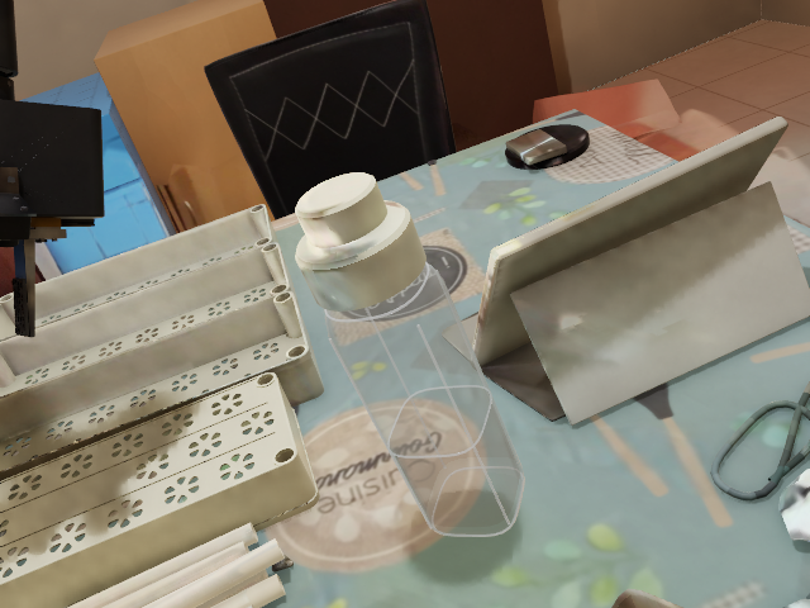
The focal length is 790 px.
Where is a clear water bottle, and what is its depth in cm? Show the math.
Position in the image: (456, 445)
Edge pixels: (381, 437), (488, 386)
Size in pixels = √((488 − 381)² + (437 − 386)²) = 119 px
Physical size ≈ 7.7 cm
Depth = focal length × physical size ÷ size in pixels = 790 × 7.7 ÷ 119 = 51.1 cm
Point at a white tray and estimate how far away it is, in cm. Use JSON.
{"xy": [153, 304], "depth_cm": 92.0}
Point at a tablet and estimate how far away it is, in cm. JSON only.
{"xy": [643, 278], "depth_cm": 59.8}
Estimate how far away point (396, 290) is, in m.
0.433
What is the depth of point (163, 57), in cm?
181.8
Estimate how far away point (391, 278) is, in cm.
42.9
